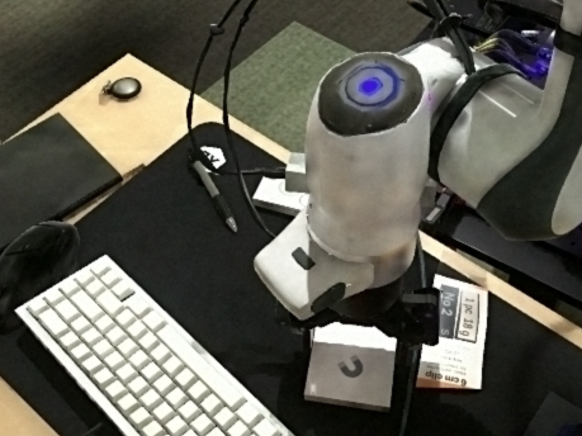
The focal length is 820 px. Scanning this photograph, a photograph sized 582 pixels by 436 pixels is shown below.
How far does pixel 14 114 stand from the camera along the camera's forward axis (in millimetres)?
2167

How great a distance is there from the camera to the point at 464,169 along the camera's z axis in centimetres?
58.0

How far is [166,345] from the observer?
0.822 metres

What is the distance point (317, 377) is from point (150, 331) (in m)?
0.176

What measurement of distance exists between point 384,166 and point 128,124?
0.594 meters

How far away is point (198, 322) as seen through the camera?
2.855 feet

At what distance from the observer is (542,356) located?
83.0 cm

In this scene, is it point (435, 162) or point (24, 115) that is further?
point (24, 115)

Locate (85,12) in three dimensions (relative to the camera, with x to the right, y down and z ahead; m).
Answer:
(-0.611, -0.613, 2.425)

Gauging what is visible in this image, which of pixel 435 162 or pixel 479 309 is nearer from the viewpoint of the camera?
pixel 435 162

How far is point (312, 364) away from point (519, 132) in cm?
36.0

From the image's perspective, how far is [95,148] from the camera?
1.038m

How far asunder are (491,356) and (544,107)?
0.368 metres

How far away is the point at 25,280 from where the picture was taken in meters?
0.864

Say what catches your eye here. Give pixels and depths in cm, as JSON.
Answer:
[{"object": "white keyboard", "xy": [113, 327], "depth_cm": 83.7}, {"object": "black notebook", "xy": [23, 178], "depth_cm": 99.1}]

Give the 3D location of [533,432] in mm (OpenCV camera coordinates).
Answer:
(221, 196, 759)

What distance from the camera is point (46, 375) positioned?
83.8cm

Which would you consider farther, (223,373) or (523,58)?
(523,58)
